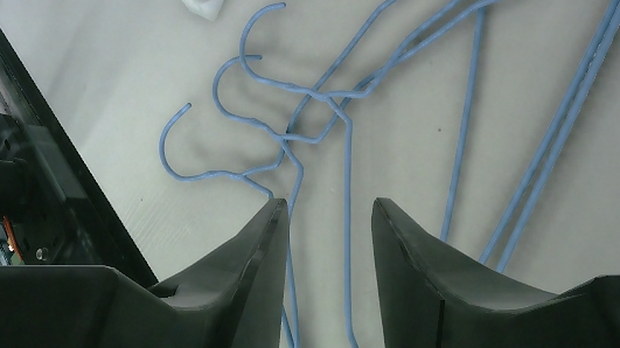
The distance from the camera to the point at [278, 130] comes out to 0.335 metres.
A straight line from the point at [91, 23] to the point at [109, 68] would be 0.059 metres long.
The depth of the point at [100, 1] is 0.466 metres.
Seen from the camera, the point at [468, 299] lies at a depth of 0.067 metres.
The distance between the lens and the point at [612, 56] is 0.228 metres.
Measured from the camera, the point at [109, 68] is 0.450 metres away.
